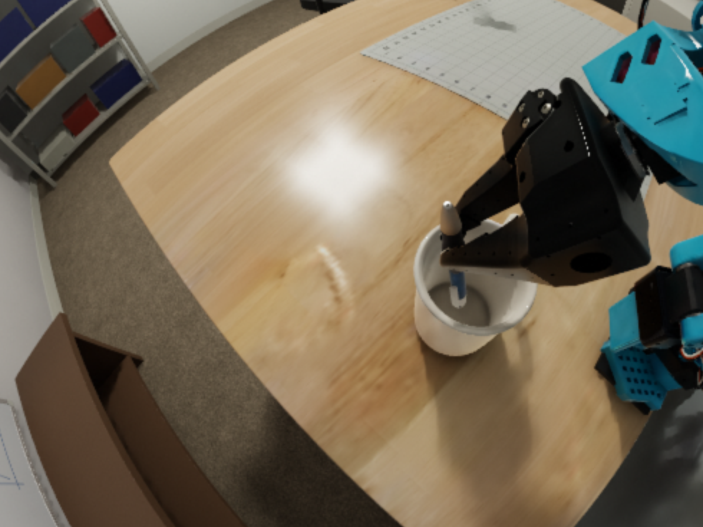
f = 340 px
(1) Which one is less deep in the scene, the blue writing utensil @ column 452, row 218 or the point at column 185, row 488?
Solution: The blue writing utensil @ column 452, row 218
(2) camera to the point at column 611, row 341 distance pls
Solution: 218 millimetres
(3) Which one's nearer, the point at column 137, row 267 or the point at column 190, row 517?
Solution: The point at column 190, row 517
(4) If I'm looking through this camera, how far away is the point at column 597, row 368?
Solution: 235 millimetres
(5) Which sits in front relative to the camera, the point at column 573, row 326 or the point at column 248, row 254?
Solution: The point at column 573, row 326
